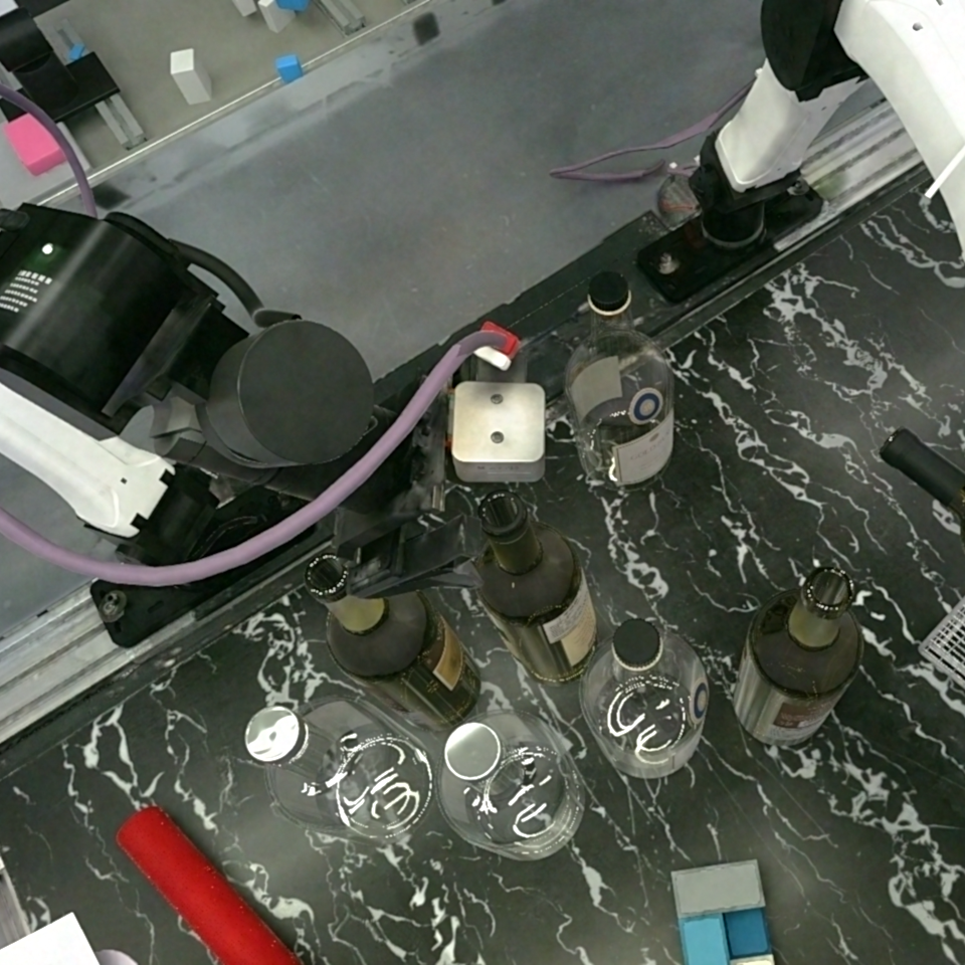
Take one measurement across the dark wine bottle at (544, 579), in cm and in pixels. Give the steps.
Real size: about 7.2 cm
Endpoints: (485, 610), (580, 562)
Size in pixels = sqrt((580 - 485)^2 + (610 - 562)^2) = 106 px
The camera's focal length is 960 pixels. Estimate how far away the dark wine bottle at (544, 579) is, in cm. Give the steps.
Distance from the camera = focal length * real size / size in pixels = 960 * 7.2 / 106 = 65.2 cm
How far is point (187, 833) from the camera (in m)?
0.782
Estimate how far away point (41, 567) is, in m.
0.893
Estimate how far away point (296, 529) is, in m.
0.355
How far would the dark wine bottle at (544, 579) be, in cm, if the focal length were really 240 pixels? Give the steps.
Distance from the camera = focal length * real size / size in pixels = 240 * 7.2 / 106 = 16.3 cm
